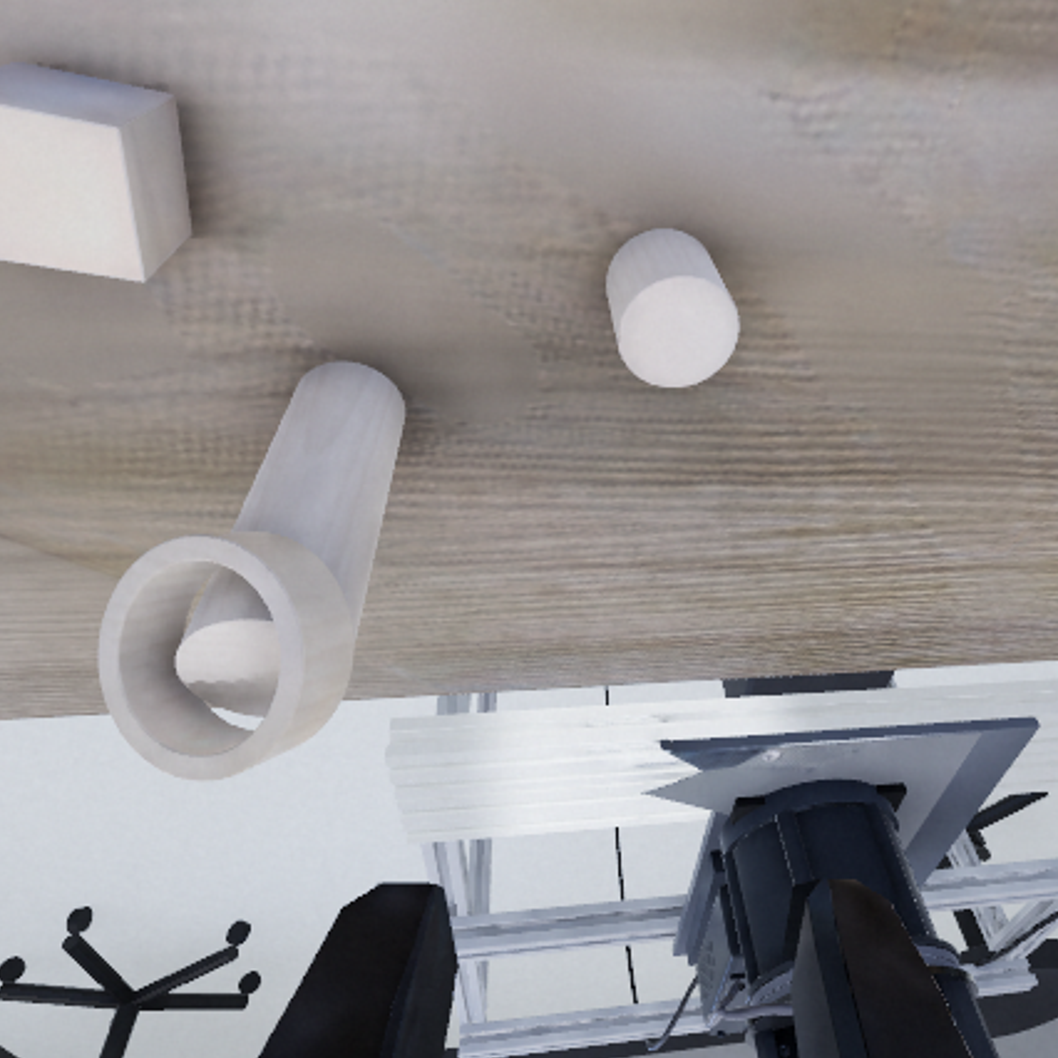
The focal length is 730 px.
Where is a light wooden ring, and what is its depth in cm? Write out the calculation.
Location: (296, 594)
Edge pixels: (106, 702), (342, 592)
Apparent size = sqrt((342 - 106)^2 + (702 - 592)^2) = 260 px
Real size ≈ 4.3 cm
Distance = focal length * real size / apparent size = 730 * 4.3 / 260 = 12.1 cm
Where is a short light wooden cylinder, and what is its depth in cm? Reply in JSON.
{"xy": [691, 316], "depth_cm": 16.7}
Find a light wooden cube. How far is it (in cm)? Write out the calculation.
Location: (38, 172)
Edge pixels: (44, 265), (74, 74)
Apparent size = sqrt((74 - 44)^2 + (265 - 74)^2) = 193 px
Real size ≈ 3.9 cm
Distance = focal length * real size / apparent size = 730 * 3.9 / 193 = 14.8 cm
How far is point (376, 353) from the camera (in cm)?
19.6
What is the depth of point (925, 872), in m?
0.44
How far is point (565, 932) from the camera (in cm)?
45.5
